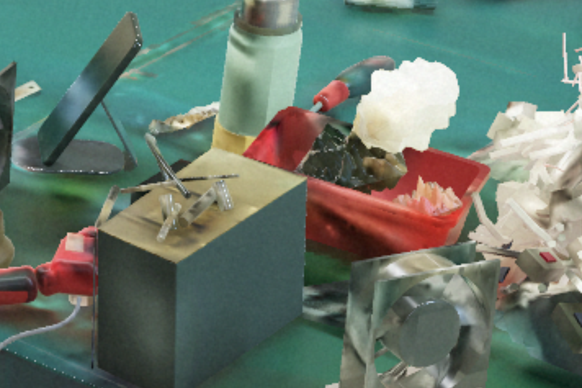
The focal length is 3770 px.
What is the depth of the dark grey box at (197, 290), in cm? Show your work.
True span: about 20.8 cm
Endpoints: (194, 387), (202, 155)
Span in pixels = sqrt((202 - 194)^2 + (387 - 155)^2) = 232 px
Distance = focal length * true span / span in pixels = 3770 * 20.8 / 232 = 338.0 cm
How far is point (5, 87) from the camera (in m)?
3.40
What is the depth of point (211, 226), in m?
3.12
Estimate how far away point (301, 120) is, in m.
3.50
